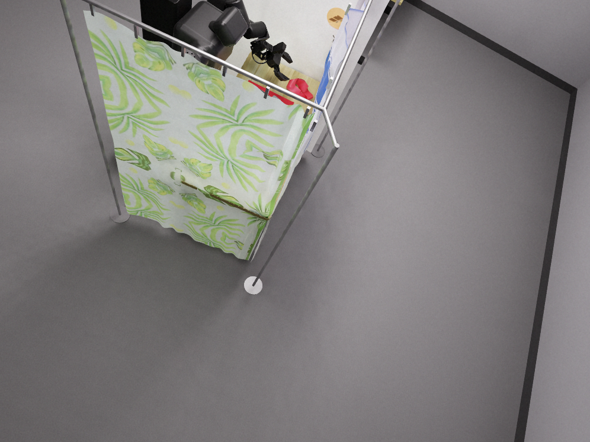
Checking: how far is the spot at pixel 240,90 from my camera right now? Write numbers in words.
one hundred forty-seven centimetres

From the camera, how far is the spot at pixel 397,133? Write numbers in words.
three hundred sixty-three centimetres

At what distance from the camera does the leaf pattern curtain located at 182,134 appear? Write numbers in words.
one hundred eighty-one centimetres

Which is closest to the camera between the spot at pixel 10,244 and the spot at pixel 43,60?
the spot at pixel 10,244

